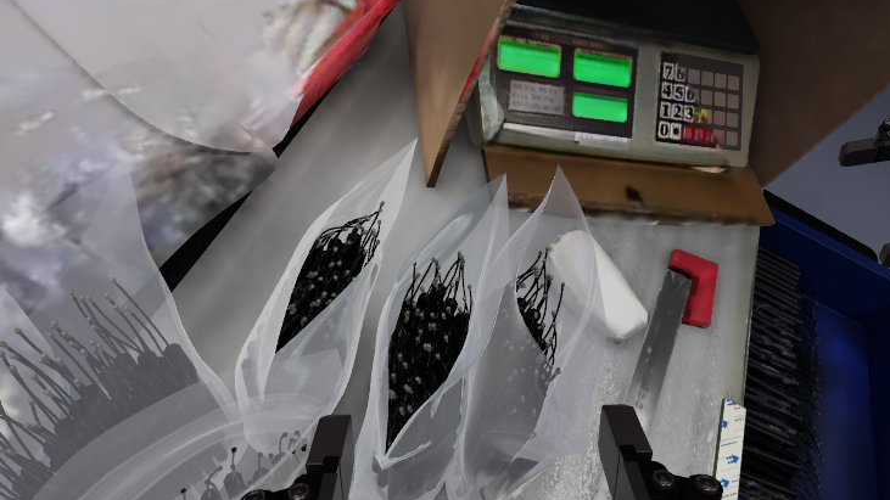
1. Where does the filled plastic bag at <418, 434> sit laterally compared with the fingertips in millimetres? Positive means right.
-22
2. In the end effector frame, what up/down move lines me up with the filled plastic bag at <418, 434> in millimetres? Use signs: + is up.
-77
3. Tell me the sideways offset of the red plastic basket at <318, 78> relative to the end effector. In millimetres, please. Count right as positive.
-111
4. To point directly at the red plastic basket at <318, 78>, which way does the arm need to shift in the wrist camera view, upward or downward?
up
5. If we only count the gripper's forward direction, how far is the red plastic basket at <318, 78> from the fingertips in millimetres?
374
